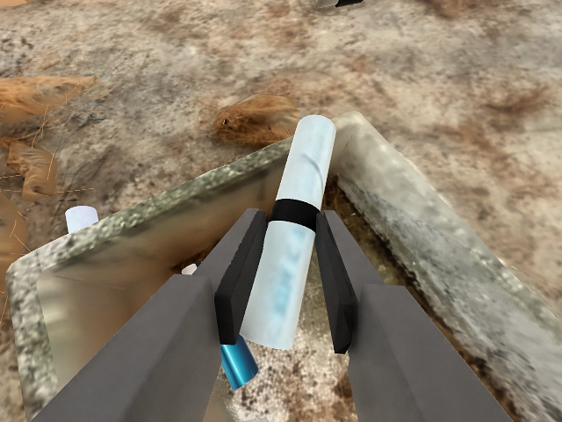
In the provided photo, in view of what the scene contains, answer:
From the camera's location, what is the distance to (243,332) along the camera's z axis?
0.063m

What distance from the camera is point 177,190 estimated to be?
0.369 ft

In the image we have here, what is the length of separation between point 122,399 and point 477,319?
6.72 inches

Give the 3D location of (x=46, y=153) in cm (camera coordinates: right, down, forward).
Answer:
(-22.5, -5.5, 19.6)

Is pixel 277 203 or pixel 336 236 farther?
pixel 277 203

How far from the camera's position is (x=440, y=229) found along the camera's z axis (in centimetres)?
11.4

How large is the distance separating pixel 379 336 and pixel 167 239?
127 mm

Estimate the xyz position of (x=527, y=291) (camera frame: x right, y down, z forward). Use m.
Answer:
(0.119, 0.039, 0.099)

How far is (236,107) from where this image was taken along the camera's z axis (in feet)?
0.689

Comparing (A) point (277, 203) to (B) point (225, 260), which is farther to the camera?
(A) point (277, 203)

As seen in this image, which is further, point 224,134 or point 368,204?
point 224,134

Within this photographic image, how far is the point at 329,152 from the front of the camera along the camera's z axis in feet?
0.288

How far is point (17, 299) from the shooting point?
0.301ft

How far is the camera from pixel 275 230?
0.240 feet

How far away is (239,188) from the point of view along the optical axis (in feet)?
0.391

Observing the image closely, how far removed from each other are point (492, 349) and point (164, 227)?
203mm

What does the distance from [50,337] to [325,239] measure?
0.406ft
